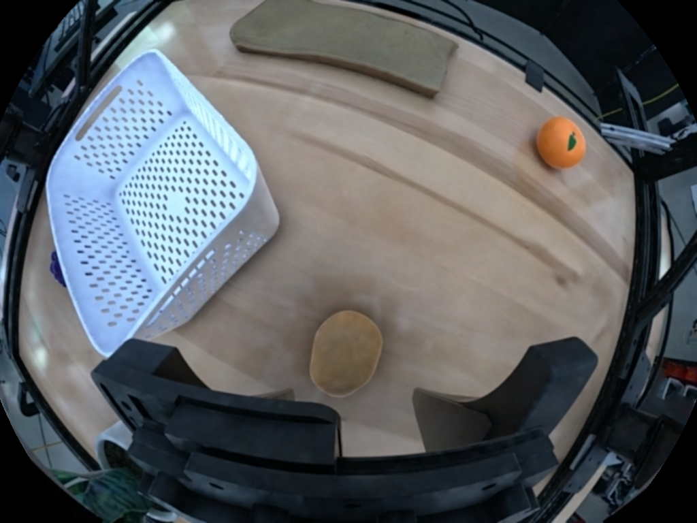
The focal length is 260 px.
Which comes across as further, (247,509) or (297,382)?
(297,382)

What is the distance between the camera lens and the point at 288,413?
0.035 m

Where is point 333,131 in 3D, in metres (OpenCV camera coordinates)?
(-0.013, -0.107, 0.195)

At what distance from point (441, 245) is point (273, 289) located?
130 mm

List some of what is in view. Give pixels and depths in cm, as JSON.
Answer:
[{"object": "folded olive brown cloth", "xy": [308, 41], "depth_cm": 19.3}, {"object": "white basket", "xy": [94, 185], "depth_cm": 15.9}, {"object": "round orange produce", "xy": [565, 152], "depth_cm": 16.0}]

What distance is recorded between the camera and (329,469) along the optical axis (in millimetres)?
28

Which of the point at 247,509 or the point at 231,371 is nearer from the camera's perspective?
the point at 247,509

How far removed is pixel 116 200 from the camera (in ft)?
0.606

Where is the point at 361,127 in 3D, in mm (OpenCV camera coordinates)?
(11, -111, 195)

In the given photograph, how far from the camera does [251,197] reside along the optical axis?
4.01 inches

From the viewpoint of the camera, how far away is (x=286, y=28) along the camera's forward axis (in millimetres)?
193

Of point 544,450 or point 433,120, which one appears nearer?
point 544,450

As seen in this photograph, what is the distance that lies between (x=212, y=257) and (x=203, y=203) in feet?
0.339

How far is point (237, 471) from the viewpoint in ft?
0.081

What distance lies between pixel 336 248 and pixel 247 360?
11.1 cm

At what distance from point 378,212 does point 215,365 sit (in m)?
0.178

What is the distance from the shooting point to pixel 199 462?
2.5cm

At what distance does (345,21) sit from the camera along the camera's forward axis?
0.197m
